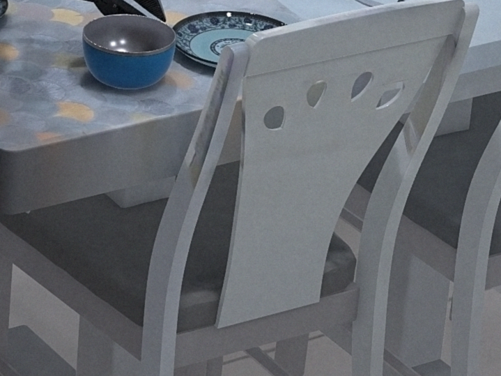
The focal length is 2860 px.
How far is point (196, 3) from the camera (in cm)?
400.1
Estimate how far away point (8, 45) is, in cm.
382.4
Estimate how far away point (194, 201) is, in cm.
367.8
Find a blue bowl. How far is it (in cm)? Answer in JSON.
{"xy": [142, 51], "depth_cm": 378.9}
